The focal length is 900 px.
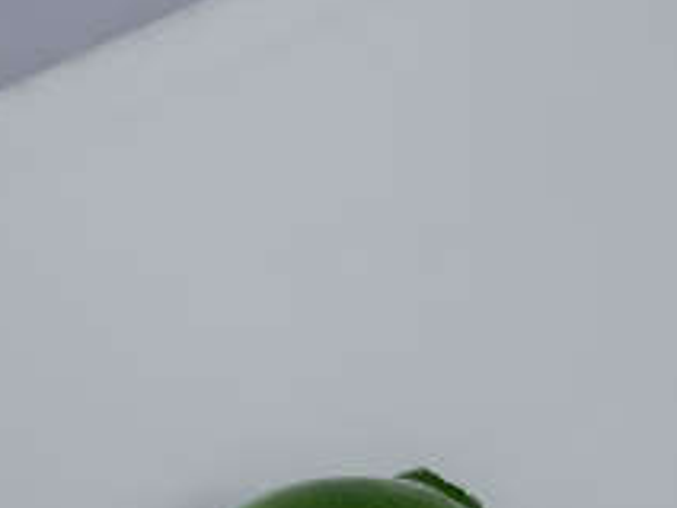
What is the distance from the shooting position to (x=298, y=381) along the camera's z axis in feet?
0.650

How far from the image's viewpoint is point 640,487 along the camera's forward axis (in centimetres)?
19.2

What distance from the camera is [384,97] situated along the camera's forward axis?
9.89 inches

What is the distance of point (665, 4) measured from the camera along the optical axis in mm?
283

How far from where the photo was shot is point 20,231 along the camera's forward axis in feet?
0.703

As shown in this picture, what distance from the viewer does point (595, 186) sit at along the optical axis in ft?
0.782

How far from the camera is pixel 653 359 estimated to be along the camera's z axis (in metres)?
0.210
